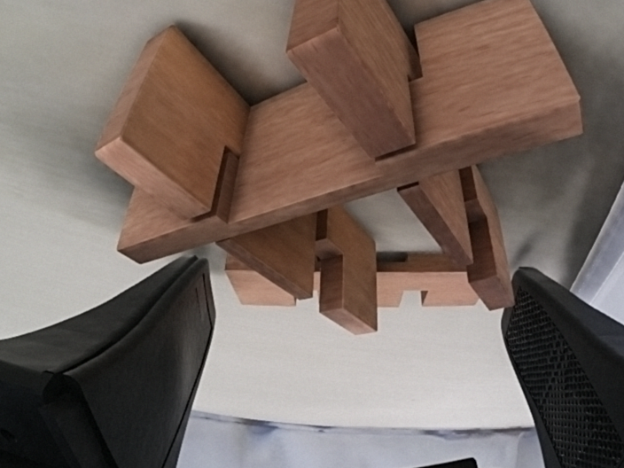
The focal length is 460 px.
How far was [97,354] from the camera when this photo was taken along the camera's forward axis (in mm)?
68

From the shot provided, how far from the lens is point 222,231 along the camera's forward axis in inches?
2.67

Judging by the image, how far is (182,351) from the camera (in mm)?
97

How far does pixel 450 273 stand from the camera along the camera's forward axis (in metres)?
0.12

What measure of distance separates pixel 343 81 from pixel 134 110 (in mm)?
28

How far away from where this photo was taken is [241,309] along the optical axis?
0.540 ft

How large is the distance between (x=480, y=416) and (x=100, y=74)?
17.21 inches

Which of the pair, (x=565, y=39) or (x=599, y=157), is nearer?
(x=565, y=39)

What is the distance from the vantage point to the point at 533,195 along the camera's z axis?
9.7 cm

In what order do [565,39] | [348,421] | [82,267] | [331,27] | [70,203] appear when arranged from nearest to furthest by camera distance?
[331,27]
[565,39]
[70,203]
[82,267]
[348,421]

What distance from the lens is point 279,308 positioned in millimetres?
162

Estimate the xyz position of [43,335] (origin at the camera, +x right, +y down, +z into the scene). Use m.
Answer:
(-0.049, 0.019, 0.072)

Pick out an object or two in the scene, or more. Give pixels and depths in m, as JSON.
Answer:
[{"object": "notched wooden stick", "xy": [353, 33], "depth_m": 0.040}]

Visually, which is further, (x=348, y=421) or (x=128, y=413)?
(x=348, y=421)

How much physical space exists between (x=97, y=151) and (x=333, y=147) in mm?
31

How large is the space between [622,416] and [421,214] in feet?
0.17

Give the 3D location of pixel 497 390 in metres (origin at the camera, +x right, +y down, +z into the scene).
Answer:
(0.129, 0.112, 0.291)

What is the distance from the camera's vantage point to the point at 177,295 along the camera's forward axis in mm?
99
